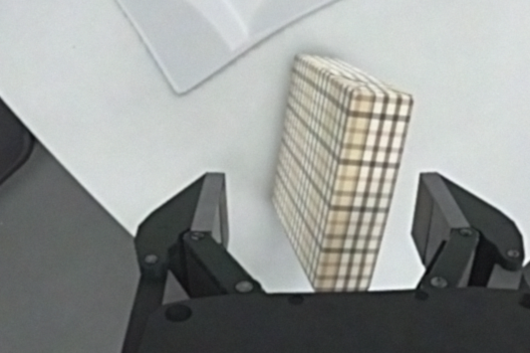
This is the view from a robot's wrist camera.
1. In the direction the gripper is pointing, how far off is the beige plaid box at (315, 163)?
A) 2.6 inches
B) 4.4 inches
A) 2.6 inches
